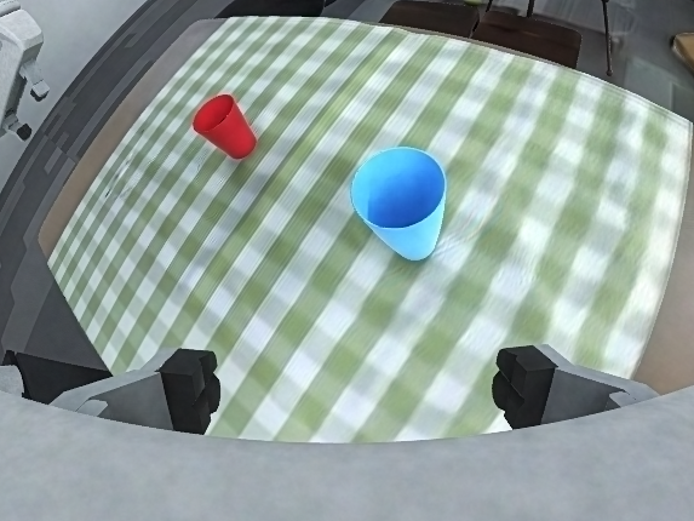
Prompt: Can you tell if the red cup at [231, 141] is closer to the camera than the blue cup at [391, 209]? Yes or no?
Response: no

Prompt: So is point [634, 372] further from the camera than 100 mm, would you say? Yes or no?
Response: yes

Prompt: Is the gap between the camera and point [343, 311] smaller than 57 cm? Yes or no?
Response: yes

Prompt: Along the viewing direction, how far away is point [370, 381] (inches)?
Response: 13.3 in from the camera.

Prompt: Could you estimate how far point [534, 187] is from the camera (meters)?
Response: Depth: 0.354 m.

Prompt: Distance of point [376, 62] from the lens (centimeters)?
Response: Roughly 49.0 cm.

